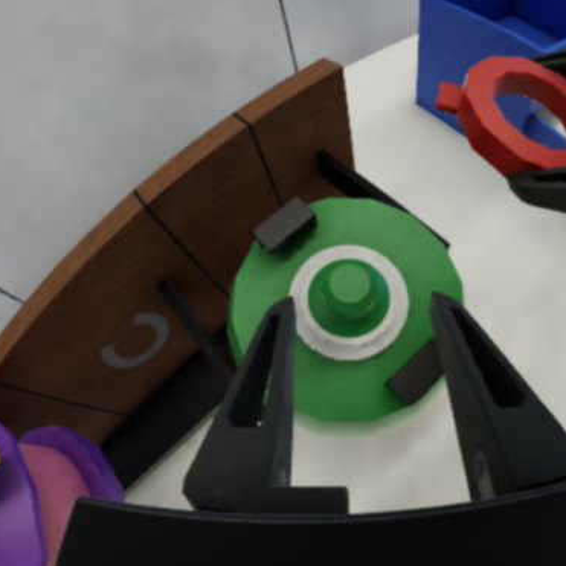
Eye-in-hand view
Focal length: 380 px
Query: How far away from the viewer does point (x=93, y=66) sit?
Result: Roughly 26 centimetres.
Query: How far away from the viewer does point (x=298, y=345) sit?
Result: Roughly 15 centimetres.
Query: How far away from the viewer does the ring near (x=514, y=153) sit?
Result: Roughly 11 centimetres.
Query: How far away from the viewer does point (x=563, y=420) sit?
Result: Roughly 21 centimetres.
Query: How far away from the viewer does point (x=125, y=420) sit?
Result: Roughly 28 centimetres.
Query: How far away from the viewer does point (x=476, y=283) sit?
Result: Roughly 27 centimetres.
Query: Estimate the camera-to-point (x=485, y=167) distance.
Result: Roughly 31 centimetres.
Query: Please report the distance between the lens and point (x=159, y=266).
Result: 20 centimetres from the camera.
